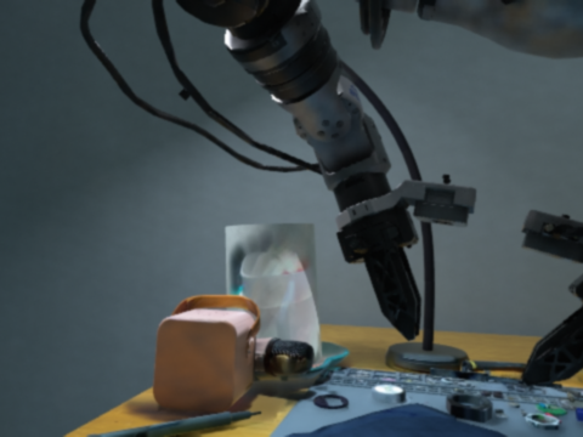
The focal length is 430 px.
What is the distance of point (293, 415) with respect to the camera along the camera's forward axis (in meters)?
0.387

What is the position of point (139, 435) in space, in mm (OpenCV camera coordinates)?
(-113, 162, 333)

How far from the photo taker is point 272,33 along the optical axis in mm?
272

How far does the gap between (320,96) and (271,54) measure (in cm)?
5.1

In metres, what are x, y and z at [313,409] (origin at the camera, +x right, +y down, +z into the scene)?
(0.022, 0.178, 0.402)

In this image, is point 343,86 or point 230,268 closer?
point 343,86

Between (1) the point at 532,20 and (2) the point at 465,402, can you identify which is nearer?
(1) the point at 532,20

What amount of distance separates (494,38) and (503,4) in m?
0.029

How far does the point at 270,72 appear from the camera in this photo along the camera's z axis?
0.956ft

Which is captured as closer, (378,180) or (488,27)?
(488,27)

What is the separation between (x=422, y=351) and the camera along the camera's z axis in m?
0.556

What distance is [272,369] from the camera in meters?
0.446

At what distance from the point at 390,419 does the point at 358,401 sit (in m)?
0.060

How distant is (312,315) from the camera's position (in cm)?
53.5

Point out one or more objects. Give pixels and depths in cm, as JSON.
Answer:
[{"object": "desk lamp", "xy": [426, 353], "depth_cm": 54.3}, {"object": "grey-green pen", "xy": [168, 426], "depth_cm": 34.3}, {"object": "silver round metal block", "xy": [381, 391], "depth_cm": 42.7}]

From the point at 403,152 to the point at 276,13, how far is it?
36.2 cm

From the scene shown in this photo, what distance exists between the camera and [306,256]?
533 mm

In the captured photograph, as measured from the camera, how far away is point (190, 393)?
0.400m
